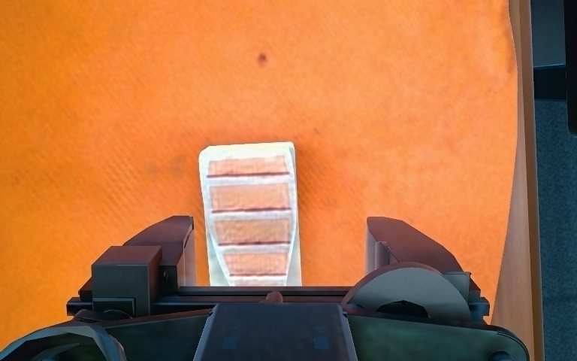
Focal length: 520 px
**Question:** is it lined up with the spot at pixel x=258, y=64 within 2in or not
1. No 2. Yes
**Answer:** 1

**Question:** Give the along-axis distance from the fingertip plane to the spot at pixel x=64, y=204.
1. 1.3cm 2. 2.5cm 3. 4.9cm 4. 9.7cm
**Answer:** 3

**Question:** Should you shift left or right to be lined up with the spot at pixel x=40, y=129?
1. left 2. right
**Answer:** 1

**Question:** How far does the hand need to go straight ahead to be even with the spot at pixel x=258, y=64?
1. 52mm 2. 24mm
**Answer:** 1

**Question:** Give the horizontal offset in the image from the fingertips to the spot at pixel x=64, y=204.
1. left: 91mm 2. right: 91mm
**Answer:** 1

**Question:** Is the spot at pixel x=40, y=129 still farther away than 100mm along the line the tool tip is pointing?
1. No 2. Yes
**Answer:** 1

